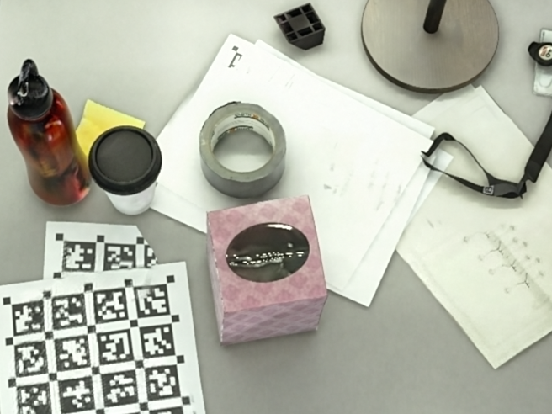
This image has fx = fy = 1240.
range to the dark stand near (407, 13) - 1.54 m.
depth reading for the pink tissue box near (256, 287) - 1.29 m.
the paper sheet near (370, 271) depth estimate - 1.43 m.
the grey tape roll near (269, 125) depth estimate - 1.44 m.
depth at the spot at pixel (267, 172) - 1.42 m.
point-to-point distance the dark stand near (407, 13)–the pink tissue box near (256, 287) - 0.45 m.
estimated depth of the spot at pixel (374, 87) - 1.52 m.
